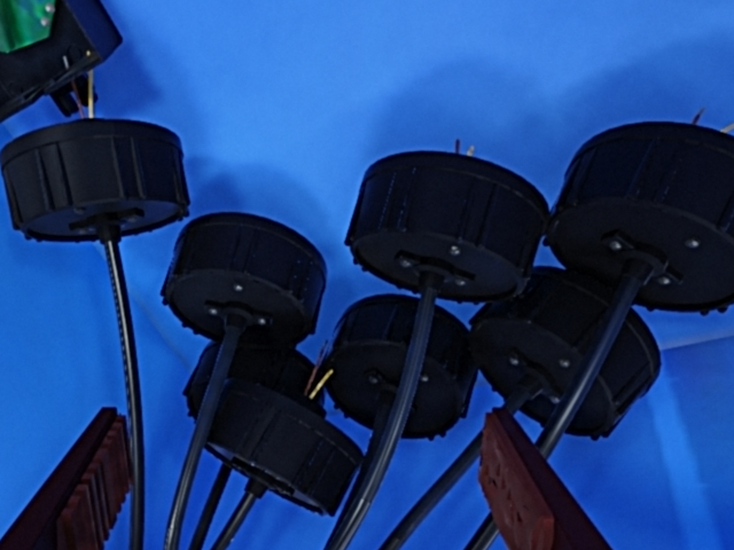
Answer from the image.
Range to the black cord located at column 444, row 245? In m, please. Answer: It's 0.219 m away.
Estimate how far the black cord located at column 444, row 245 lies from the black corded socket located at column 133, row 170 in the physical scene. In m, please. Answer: Around 0.115 m.
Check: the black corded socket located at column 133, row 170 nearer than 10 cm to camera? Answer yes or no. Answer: no
